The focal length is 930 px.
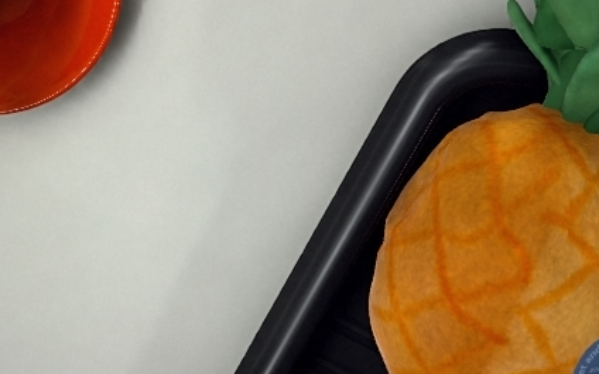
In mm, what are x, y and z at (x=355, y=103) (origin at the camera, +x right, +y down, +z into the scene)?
(18, -26, 299)

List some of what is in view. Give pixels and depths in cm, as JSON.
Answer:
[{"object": "orange pineapple", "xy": [544, 280], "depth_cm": 21.4}]

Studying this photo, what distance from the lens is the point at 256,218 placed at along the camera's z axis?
0.316 m

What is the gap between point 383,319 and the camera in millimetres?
247

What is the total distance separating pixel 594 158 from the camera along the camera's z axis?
8.70 inches

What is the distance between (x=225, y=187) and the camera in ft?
1.033

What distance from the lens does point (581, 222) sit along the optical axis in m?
0.215

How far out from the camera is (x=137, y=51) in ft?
1.004

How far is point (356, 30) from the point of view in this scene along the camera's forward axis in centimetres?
29.2

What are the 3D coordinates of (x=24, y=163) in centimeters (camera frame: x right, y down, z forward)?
(-8.7, -0.8, 32.4)

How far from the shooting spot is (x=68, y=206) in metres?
0.326
